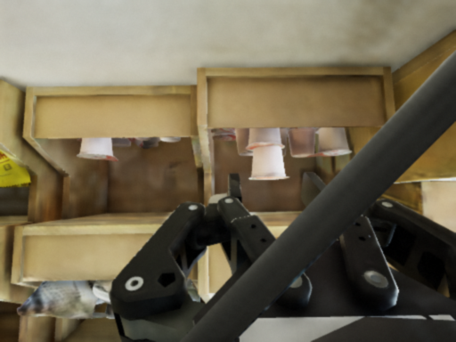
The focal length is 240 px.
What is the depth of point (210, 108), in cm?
19.5
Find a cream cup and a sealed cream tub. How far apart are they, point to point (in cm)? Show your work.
Cream cup: pixel (267, 162), depth ≈ 19.9 cm
Sealed cream tub: pixel (337, 142), depth ≈ 23.7 cm
Gap across the image ≈ 8.0 cm
Depth gap = 23.7 - 19.9 = 3.8 cm
Straight-line distance = sqrt(gap across the image^2 + depth gap^2) = sqrt(8.0^2 + 3.8^2) = 8.9 cm
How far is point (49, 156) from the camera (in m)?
0.242
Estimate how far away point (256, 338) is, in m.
0.060
